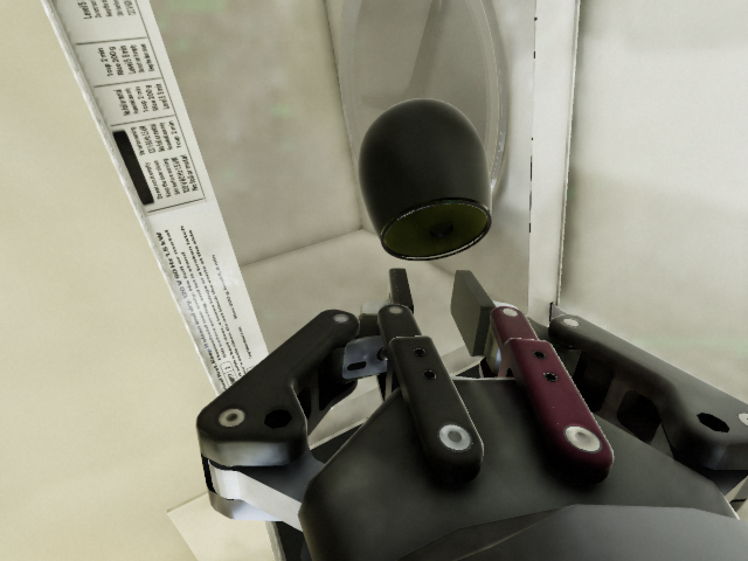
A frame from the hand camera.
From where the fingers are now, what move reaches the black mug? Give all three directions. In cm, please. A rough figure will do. 2 cm right, 3 cm up, 11 cm forward
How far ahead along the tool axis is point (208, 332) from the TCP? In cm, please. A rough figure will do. 3 cm
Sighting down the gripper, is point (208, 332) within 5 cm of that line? no
